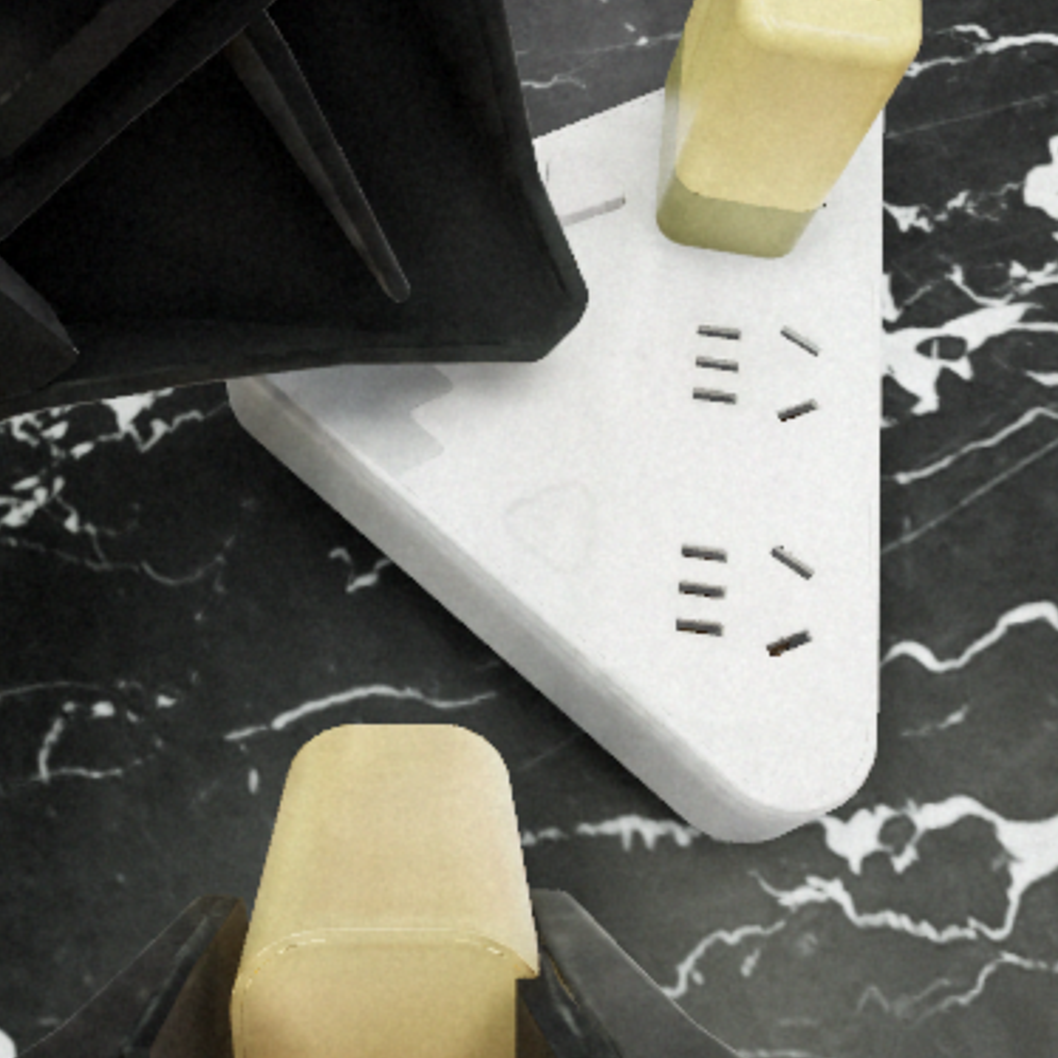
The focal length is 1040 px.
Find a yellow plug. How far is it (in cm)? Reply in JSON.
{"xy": [742, 123], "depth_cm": 15.8}
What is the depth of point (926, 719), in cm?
19.0
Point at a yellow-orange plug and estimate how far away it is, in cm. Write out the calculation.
Position in the image: (326, 1005)
Edge pixels: (229, 1009), (514, 1009)
Size in the image = 514 - 229 = 285 px
Real size ≈ 2.5 cm
Distance = focal length × real size / size in the image = 1040 × 2.5 / 285 = 9.1 cm
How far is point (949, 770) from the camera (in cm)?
18.6
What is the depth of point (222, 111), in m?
0.115
